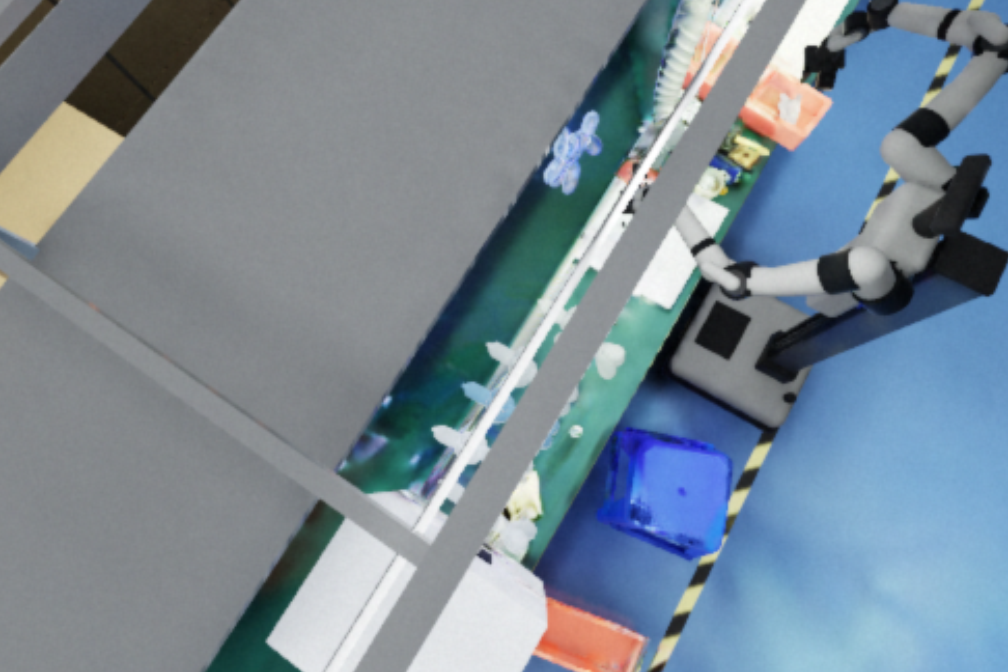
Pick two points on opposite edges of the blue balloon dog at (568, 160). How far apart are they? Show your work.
Actual span ~ 24.7 cm
Opposite edges: (551, 186), (599, 116)
Apparent span = sqrt((599 - 551)**2 + (186 - 116)**2) = 85 px
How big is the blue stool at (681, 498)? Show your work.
Actual span ~ 45.8 cm
Opposite edges: (605, 483), (727, 507)
Apparent span = sqrt((727 - 605)**2 + (507 - 483)**2) = 124 px
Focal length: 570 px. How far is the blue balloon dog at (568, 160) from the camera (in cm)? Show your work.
Distance = focal length * actual span / apparent span = 570 * 24.7 / 85 = 165.6 cm
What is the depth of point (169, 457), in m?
0.850
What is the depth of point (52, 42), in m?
0.972
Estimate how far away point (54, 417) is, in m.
0.881
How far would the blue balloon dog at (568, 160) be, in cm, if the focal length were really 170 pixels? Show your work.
Distance = focal length * actual span / apparent span = 170 * 24.7 / 85 = 49.4 cm
